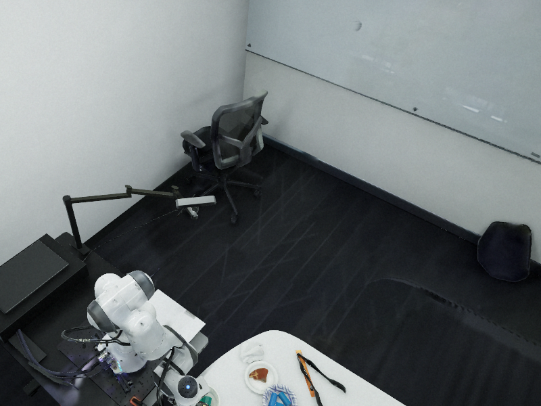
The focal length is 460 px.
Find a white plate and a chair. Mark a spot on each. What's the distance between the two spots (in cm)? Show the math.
White plate: at (259, 388), depth ≈ 206.8 cm
Chair: at (202, 145), depth ≈ 335.5 cm
Offset across the image ≈ 124.3 cm
Depth offset = 335.5 − 206.8 = 128.7 cm
Distance = √(offset across the image² + depth offset²) = √(124.3² + 128.7²) = 178.9 cm
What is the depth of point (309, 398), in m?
2.048
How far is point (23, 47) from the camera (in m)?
2.338
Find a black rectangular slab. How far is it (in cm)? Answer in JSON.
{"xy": [40, 266], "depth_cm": 221.6}
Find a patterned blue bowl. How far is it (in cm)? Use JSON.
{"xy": [288, 392], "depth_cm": 203.7}
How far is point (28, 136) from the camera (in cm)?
261.8
